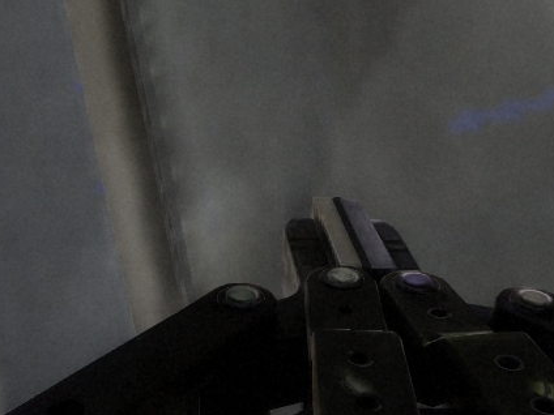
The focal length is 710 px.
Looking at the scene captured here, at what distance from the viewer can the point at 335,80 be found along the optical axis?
0.645 feet

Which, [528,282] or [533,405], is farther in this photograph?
[528,282]

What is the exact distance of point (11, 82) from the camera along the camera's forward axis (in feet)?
0.46

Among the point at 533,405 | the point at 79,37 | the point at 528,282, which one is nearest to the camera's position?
the point at 533,405

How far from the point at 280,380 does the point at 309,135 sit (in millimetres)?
87

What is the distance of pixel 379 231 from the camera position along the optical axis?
0.517 ft

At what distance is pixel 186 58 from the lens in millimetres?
168

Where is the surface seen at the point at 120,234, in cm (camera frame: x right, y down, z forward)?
(-4.0, 0.7, 17.9)

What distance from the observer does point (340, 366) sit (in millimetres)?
92

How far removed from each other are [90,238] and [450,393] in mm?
84

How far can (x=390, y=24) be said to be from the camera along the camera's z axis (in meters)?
0.21

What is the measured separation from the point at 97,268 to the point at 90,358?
0.02m

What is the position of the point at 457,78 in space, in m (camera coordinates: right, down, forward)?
(0.055, -0.039, 0.227)

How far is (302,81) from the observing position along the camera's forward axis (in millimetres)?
190

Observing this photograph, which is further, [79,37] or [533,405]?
[79,37]

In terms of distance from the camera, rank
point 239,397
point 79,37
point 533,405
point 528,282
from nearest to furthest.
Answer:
point 533,405 → point 239,397 → point 79,37 → point 528,282

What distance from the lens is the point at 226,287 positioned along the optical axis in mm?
120

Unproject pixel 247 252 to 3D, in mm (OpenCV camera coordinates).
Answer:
(-7, 11, 177)

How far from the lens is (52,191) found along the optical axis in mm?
146

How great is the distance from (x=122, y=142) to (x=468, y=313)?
100mm

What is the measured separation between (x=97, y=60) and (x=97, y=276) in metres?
0.06

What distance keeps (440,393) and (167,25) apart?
10.5cm
